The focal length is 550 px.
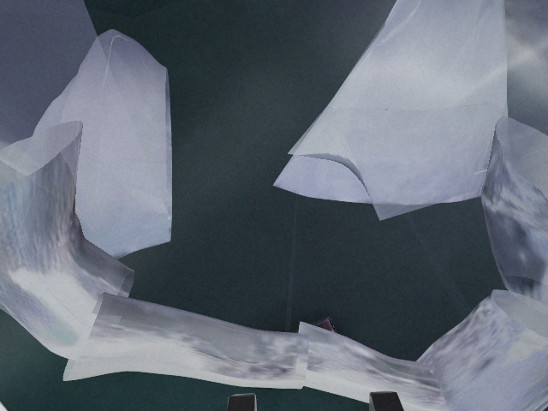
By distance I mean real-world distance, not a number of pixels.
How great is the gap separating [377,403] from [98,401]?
13.3 centimetres

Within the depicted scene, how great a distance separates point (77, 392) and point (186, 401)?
0.155 ft

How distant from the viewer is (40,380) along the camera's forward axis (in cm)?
23.9

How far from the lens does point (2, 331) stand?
0.240 m

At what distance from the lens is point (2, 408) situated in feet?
0.780

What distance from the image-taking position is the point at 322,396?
238 millimetres

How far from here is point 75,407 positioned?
0.238m

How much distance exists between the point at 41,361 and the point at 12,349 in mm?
14

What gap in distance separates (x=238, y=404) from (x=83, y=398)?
10.6 centimetres

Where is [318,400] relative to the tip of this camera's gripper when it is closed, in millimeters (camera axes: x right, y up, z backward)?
(7, -19, -64)

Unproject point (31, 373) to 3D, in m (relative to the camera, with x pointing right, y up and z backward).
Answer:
(-0.105, -0.073, -0.239)

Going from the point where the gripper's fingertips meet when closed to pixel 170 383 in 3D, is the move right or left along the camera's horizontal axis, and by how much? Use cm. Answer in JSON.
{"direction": "left", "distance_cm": 5.7}

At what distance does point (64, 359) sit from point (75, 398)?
0.018m

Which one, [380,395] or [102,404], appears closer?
[380,395]

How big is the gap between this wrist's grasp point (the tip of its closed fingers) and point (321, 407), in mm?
68

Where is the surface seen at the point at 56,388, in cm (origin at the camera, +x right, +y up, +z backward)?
(-9.4, -7.9, -23.9)

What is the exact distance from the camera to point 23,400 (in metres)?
0.239

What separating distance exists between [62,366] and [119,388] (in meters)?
0.027

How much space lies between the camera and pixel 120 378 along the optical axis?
9.40 inches

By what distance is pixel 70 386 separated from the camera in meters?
0.239

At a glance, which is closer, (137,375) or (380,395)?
(380,395)

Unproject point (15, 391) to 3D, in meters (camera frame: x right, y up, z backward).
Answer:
(-0.112, -0.081, -0.239)

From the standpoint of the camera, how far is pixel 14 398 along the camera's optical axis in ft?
0.783
